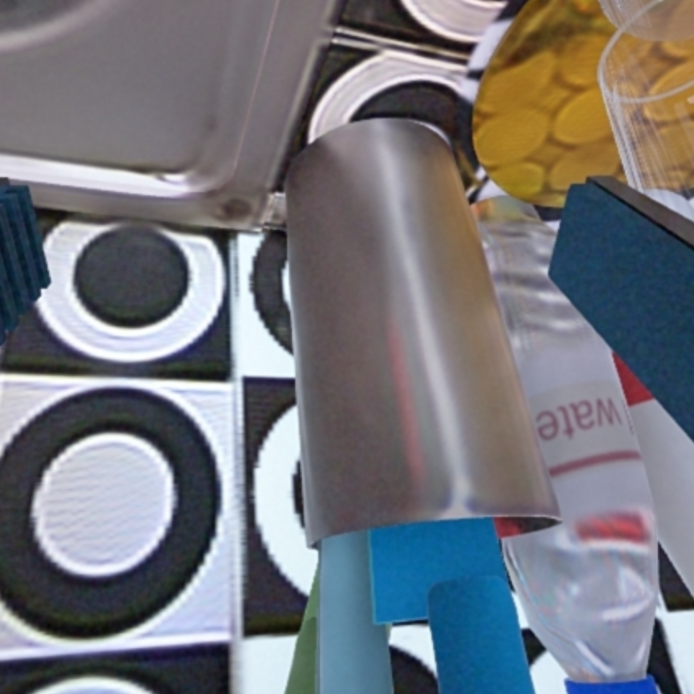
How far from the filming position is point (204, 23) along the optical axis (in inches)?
7.29

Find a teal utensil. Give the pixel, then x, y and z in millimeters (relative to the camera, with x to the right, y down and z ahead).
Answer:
(355,681), at (1, 88, 158)

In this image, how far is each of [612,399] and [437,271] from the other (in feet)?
0.320

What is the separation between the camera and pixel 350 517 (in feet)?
0.576

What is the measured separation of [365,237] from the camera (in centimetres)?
20.8

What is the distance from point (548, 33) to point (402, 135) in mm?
63

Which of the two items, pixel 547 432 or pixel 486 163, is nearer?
pixel 547 432

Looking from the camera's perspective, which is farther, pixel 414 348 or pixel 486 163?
pixel 486 163

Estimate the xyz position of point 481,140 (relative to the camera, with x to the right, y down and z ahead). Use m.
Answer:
(0.058, -0.091, 0.243)

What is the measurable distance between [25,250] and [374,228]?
14.7cm

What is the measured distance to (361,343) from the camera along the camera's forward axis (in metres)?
0.192

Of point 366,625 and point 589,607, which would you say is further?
point 589,607

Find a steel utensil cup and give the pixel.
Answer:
[381,260]

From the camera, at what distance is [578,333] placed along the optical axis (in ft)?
0.816

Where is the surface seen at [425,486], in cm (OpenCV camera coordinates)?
(2.2, 4.0, 17.0)

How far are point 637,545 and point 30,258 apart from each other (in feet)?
0.729

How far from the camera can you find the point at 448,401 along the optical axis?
18.1cm

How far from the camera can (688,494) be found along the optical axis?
251mm

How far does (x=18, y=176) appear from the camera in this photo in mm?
233
